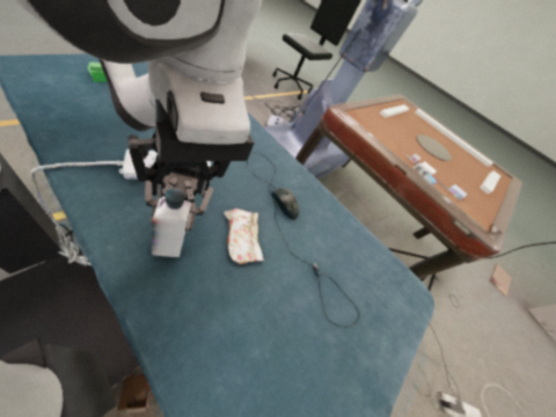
Distance of the computer mouse located at column 280, row 197 from the lens? -> 69 centimetres.
i need the depth for the long white bar located at column 459, row 143 -> 163 centimetres.
Quick one: the spot at pixel column 74, row 402 nearer the lens than the spot at pixel column 7, row 410? Write 1 for yes and 0 for no. -> 0
Which of the spot at pixel column 34, row 382 and the spot at pixel column 195, row 119 is the camera farther from? -> The spot at pixel column 34, row 382.
